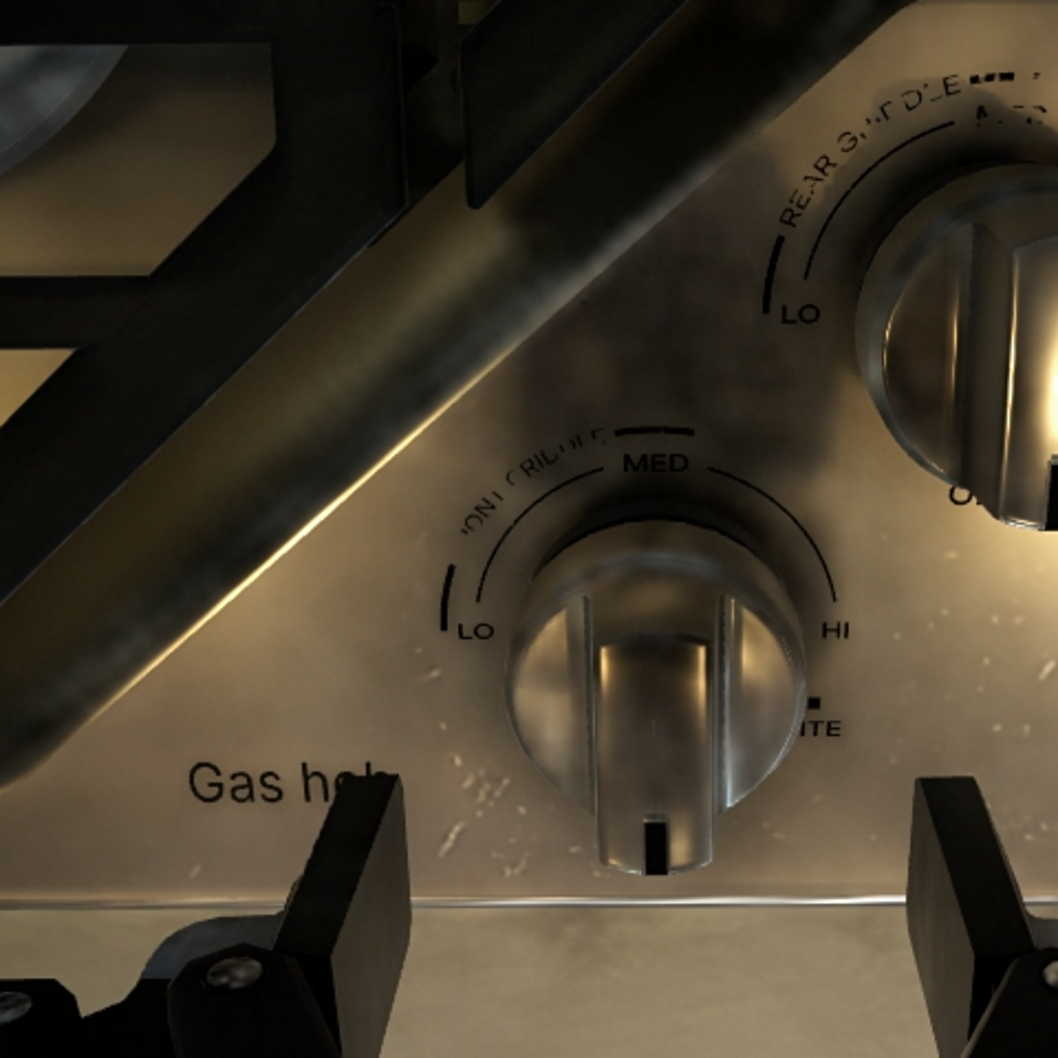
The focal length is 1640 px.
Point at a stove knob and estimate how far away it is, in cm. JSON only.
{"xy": [679, 646], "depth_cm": 20.6}
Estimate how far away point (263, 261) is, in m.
0.191
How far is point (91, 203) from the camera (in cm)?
25.7
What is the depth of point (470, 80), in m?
0.184
